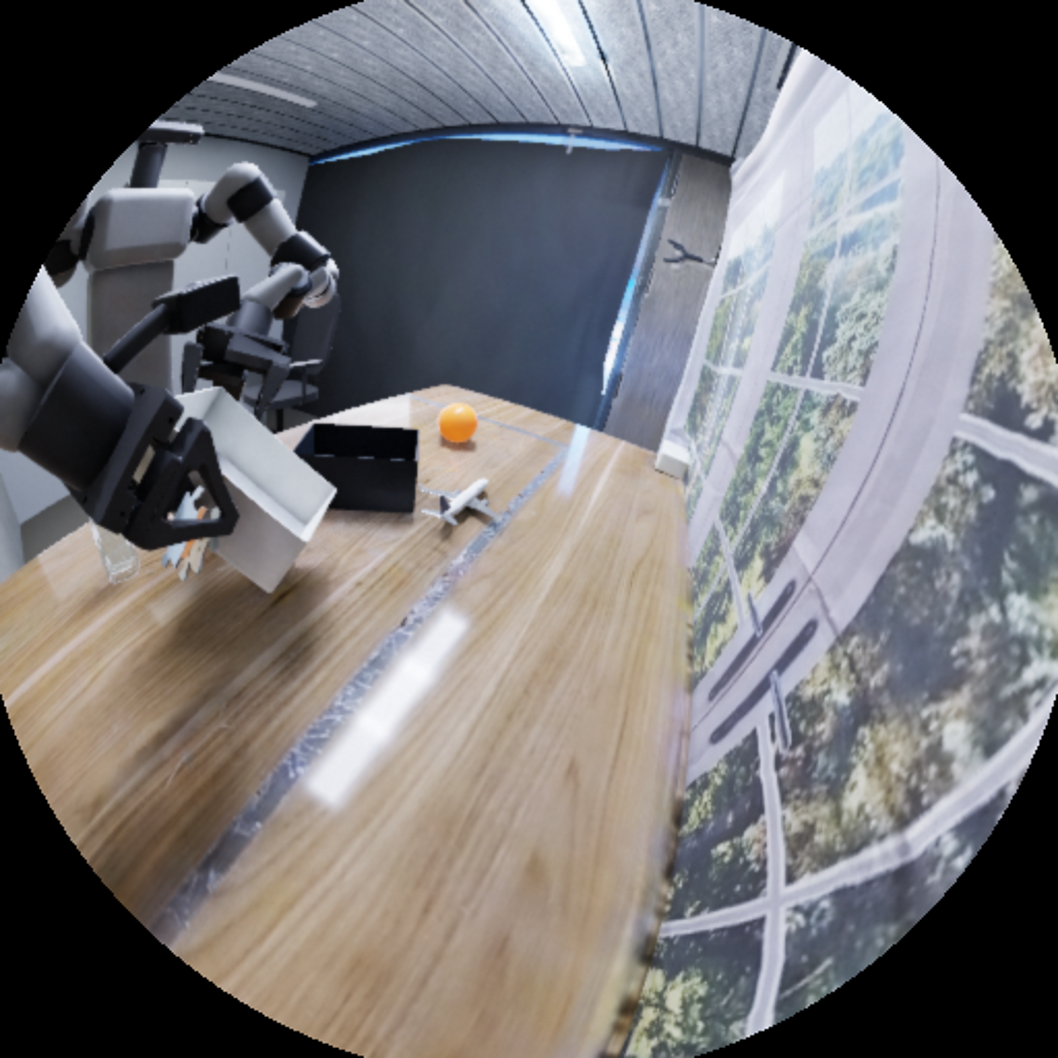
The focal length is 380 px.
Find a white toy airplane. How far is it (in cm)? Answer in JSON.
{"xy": [443, 513], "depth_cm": 44.9}
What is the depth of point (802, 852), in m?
0.09
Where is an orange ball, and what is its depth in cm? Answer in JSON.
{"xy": [451, 420], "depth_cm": 65.7}
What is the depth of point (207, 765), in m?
0.16
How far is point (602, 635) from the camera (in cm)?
37.0
